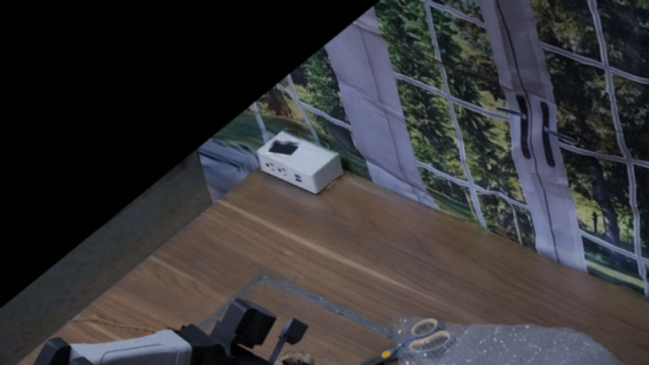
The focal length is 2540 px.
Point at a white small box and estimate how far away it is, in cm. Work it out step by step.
Position in the image: (281, 152)
Opposite edges: (262, 146), (336, 178)
Apparent span = √((336 − 262)² + (178 − 146)²) = 81 px
True span ≈ 14.9 cm
Distance = focal length × true span / apparent span = 2540 × 14.9 / 81 = 467.2 cm
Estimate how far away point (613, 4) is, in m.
3.580
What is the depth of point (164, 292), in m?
4.292
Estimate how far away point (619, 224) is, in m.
3.952
